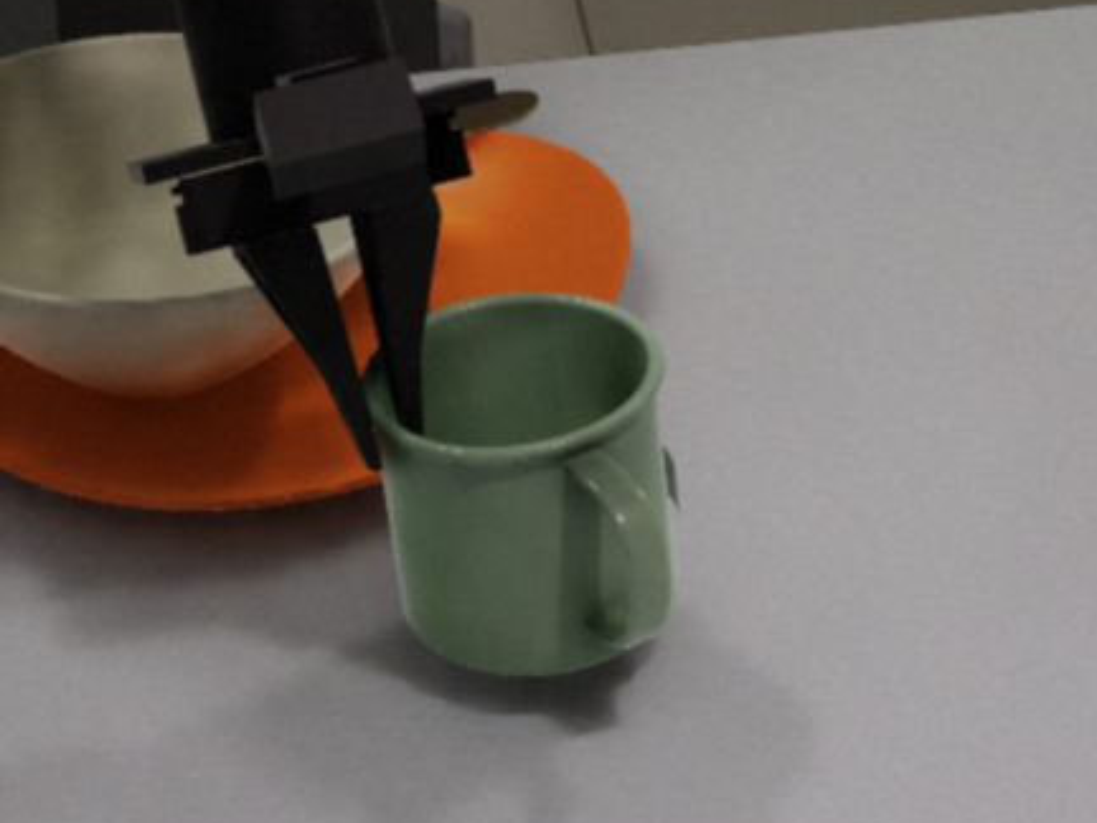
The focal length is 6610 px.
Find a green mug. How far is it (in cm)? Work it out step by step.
Pixel: (529, 585)
Edge pixels: (499, 294), (569, 670)
Apparent size = sqrt((569 - 499)**2 + (670 - 294)**2) = 382 px
True size ~ 11.4 cm
Depth = focal length * true size / apparent size = 6610 * 11.4 / 382 = 197.3 cm
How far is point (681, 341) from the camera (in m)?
2.093
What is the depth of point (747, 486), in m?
2.025
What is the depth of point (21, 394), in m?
2.073
